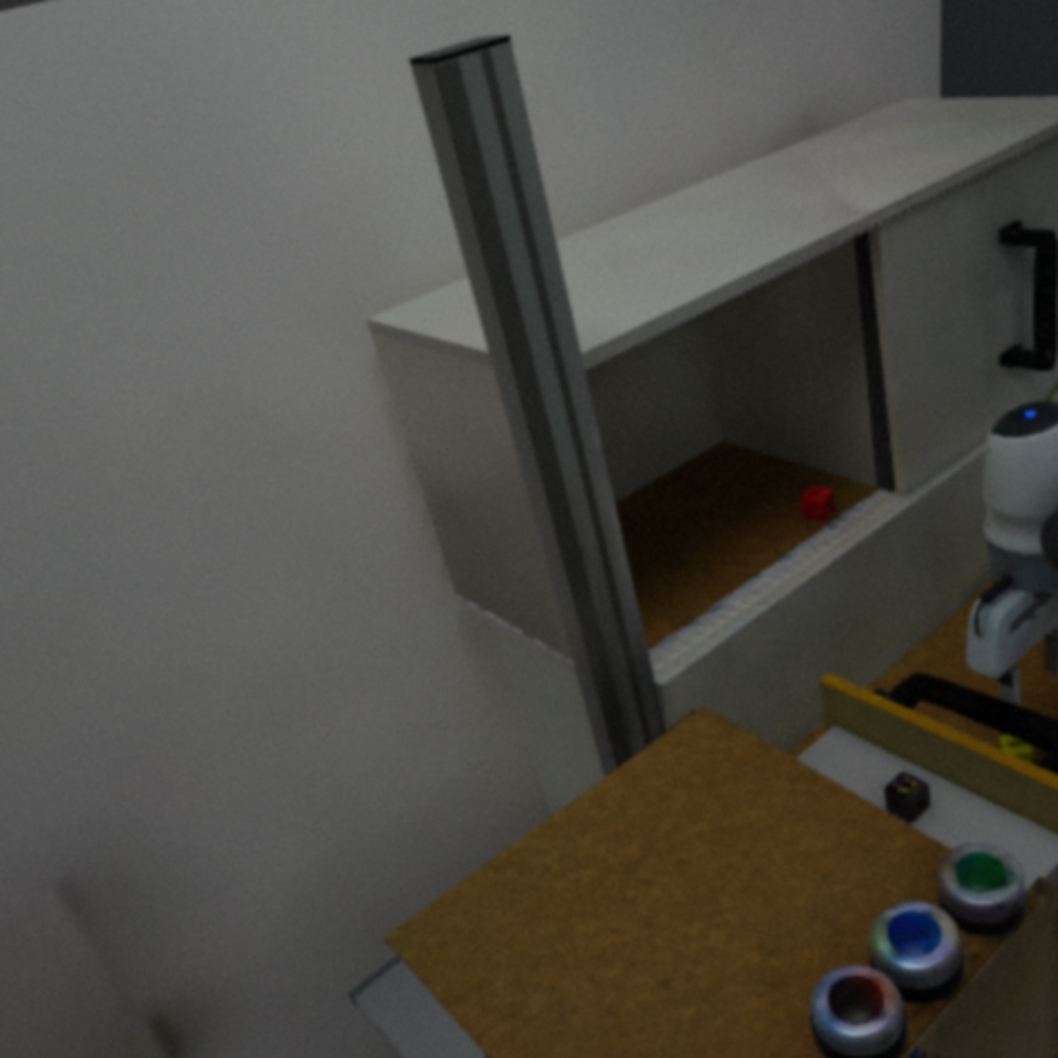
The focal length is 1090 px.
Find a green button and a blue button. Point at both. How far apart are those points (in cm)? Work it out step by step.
Green button: at (988, 915), depth: about 87.4 cm
Blue button: at (937, 984), depth: about 83.9 cm
Gap in the image plane: about 6.5 cm
Depth gap = 87.4 - 83.9 = 3.5 cm
Distance = sqrt(gap in the image plane^2 + depth gap^2) = sqrt(6.5^2 + 3.5^2) = 7.4 cm
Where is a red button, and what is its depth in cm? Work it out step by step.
Position in the image: (877, 1048)
Edges: (811, 1019), (905, 1019)
Span in the image = 905 - 811 = 94 px
Actual span: about 6.8 cm
Depth = focal length * actual span / span in the image = 1090 * 6.8 / 94 = 78.9 cm
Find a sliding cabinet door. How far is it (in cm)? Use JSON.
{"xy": [979, 259], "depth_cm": 141.8}
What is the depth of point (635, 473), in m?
1.606
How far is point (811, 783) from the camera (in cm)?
106.9
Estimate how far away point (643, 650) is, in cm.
115.1
